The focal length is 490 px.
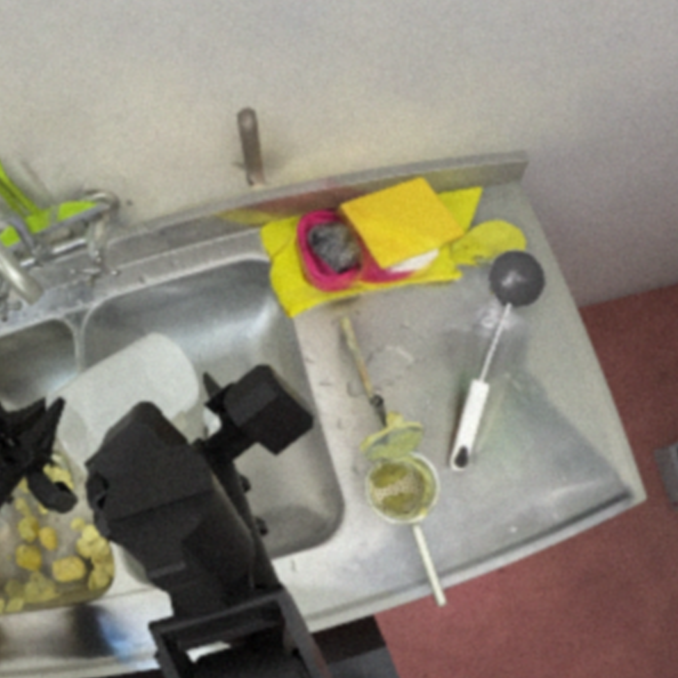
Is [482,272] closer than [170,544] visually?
No

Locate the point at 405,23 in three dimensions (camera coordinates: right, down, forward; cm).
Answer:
(5.5, -33.6, 44.7)

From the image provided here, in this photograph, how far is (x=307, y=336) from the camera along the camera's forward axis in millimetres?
669

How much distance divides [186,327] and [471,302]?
471 mm

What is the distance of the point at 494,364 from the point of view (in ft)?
2.156

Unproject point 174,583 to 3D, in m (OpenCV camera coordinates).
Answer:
(-0.073, 0.099, 0.182)

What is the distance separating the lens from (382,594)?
558 mm

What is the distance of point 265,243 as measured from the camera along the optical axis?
2.337 ft

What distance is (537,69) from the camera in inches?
21.18

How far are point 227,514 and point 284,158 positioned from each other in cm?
51.9

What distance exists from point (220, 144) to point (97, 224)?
18.5cm

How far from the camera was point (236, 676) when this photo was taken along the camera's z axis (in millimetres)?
198

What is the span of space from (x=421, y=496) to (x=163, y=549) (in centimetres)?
46.5

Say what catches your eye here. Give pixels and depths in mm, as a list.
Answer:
- grey utensil [514,291]: 690 mm
- chrome double tap [87,240]: 566 mm
- yellow sponge [391,215]: 667 mm
- yellow cleaning cloth [284,265]: 700 mm

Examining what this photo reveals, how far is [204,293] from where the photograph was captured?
76.3cm

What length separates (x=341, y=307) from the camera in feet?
2.242

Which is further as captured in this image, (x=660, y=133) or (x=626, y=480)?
(x=660, y=133)

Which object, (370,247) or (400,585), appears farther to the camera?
(370,247)
